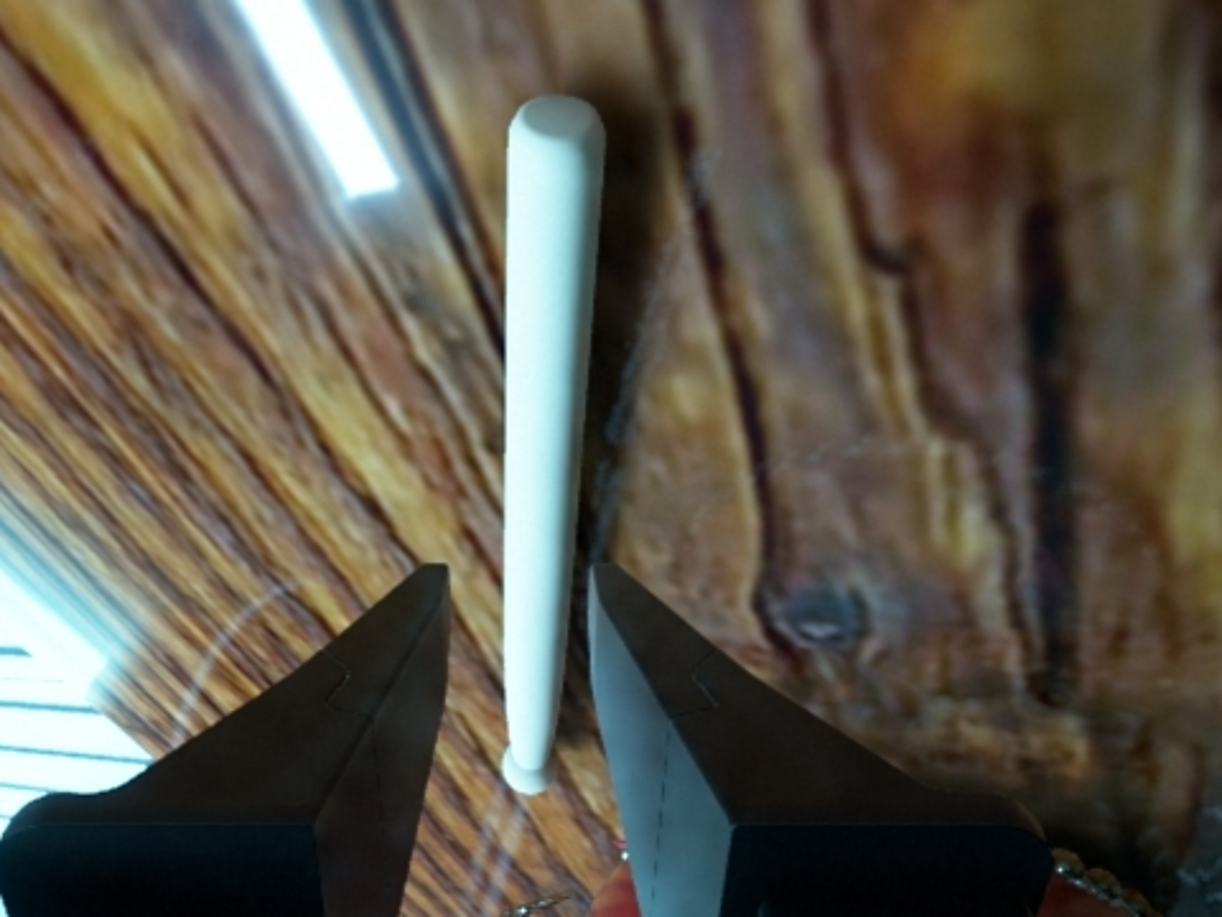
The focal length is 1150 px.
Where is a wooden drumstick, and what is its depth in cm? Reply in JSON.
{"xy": [568, 171], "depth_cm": 16.5}
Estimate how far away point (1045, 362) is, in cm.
18.7
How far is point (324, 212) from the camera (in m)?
0.207
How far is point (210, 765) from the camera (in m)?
0.107
